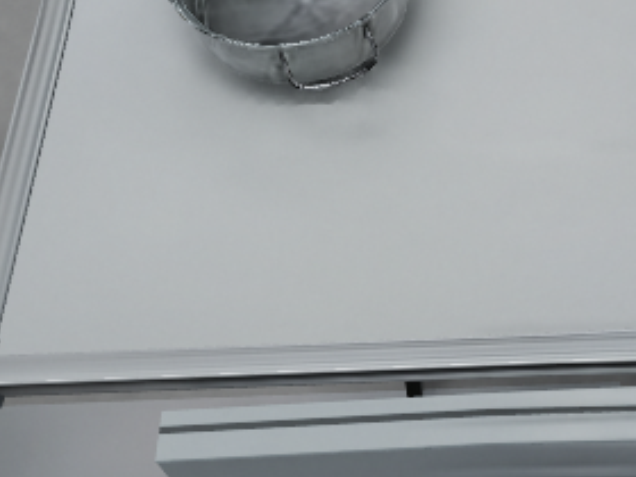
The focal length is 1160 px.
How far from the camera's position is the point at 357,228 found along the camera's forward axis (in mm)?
416

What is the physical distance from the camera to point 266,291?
16.08 inches

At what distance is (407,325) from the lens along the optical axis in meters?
0.391

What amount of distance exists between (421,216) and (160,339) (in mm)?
99

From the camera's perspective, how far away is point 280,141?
1.451 ft

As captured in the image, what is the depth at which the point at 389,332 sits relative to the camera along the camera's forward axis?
391 millimetres

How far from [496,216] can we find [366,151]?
2.25 inches

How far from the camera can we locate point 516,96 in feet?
1.425

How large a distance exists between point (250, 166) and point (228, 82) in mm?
43

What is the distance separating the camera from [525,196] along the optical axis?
0.410 metres

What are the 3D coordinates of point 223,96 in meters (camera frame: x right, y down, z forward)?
(-0.036, -0.055, 0.459)

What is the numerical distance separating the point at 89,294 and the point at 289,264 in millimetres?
70

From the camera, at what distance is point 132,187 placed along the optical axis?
1.453 feet

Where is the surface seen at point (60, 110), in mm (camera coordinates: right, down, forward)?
(-98, -50, 469)

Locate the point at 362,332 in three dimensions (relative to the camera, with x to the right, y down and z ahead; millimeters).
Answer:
(15, 32, 393)

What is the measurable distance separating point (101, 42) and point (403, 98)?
12.8 cm

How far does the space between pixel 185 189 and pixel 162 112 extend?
3.9cm

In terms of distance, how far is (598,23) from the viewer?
446 millimetres
